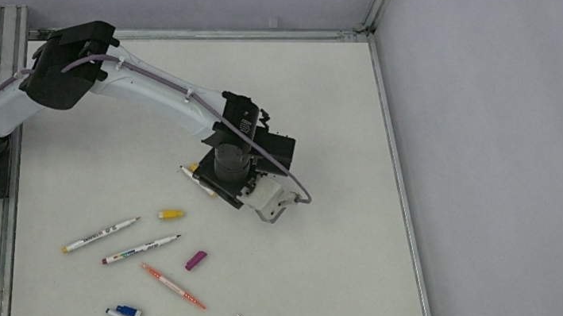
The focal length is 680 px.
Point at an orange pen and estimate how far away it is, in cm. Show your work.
Position in the image: (167, 281)
Endpoints: (140, 263), (205, 308)
Apparent size = sqrt((205 - 140)**2 + (308 - 263)**2) = 79 px
Physical size ~ 13.6 cm
Distance = focal length * physical size / apparent size = 680 * 13.6 / 79 = 117.1 cm
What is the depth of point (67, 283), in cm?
113.0
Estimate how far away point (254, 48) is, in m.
1.435
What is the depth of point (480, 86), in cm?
109.1
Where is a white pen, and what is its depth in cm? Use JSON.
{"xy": [75, 244], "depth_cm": 115.2}
